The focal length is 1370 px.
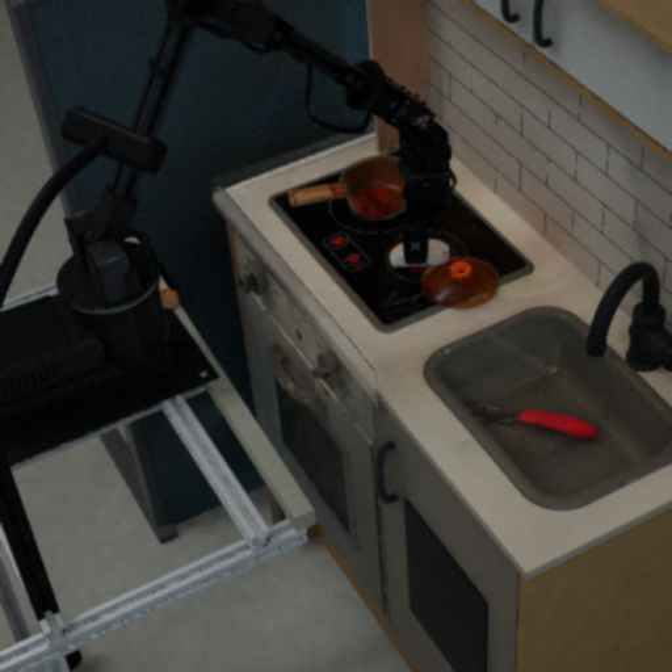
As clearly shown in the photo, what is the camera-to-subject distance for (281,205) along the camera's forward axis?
1.61 m

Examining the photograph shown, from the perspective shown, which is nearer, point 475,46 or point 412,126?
point 412,126

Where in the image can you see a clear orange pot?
[377, 189]

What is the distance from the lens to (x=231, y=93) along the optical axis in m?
1.75

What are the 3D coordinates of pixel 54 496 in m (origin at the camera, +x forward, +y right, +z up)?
(2.158, -0.442, -0.253)

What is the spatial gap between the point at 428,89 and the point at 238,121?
266 mm

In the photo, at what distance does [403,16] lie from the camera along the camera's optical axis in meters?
1.57

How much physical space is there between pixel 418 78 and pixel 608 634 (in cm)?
68.3

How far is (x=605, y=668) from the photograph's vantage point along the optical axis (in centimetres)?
141.1

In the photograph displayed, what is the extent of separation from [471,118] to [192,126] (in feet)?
1.23

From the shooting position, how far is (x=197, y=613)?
1.98m

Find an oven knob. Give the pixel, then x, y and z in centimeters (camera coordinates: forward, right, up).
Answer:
(336,378), at (147.3, 0.1, -4.6)

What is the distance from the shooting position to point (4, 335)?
51.79 inches

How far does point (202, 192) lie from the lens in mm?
1803

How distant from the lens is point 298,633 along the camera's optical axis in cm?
193.8

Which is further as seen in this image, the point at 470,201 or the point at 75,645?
the point at 470,201

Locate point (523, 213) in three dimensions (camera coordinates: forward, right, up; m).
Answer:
(1.558, 0.212, 0.139)

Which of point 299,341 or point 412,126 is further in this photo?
point 299,341

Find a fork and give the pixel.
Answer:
[562,420]

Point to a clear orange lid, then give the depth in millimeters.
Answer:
(461, 285), 1462 millimeters

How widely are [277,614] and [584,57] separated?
1.04 meters
